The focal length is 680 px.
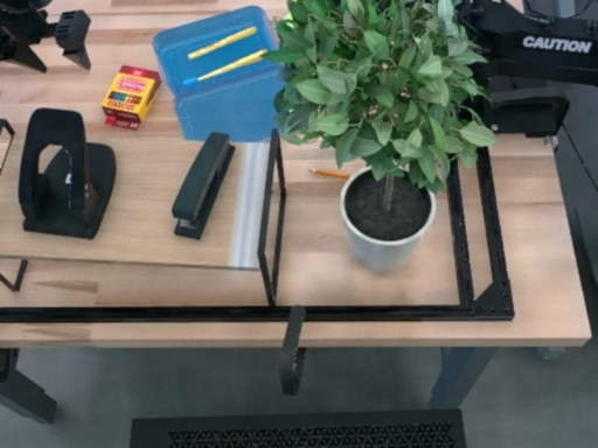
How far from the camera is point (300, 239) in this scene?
42.16 inches

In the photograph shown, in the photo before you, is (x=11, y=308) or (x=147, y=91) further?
(x=147, y=91)

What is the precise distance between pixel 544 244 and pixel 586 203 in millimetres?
1088

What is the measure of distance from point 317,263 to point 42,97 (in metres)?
0.602

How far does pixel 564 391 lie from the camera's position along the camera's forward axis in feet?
5.771

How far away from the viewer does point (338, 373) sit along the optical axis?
5.931ft

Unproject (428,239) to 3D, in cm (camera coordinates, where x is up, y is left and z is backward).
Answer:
(-2.5, -20.2, -106.1)

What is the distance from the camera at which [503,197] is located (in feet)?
3.579

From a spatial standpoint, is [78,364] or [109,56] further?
[78,364]

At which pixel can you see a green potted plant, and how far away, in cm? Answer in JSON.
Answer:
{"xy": [403, 194], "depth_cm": 96.6}

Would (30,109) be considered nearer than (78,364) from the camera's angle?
Yes

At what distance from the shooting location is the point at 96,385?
182.2 centimetres

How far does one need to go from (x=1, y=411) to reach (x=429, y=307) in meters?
1.326

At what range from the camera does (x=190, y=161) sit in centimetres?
97.3

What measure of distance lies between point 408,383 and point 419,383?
0.031 m

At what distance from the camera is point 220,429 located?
122.0 centimetres

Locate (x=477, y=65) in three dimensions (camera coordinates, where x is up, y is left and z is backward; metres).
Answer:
(0.238, -0.268, -1.023)

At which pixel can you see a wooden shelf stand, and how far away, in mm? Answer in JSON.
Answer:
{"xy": [132, 218], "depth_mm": 931}

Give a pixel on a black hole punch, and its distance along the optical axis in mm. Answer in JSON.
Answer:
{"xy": [77, 203], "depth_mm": 882}

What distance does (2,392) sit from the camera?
1.498 meters

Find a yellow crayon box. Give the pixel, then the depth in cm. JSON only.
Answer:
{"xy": [137, 83], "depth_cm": 120.1}

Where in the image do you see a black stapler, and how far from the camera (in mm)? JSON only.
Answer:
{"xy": [199, 198], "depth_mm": 880}
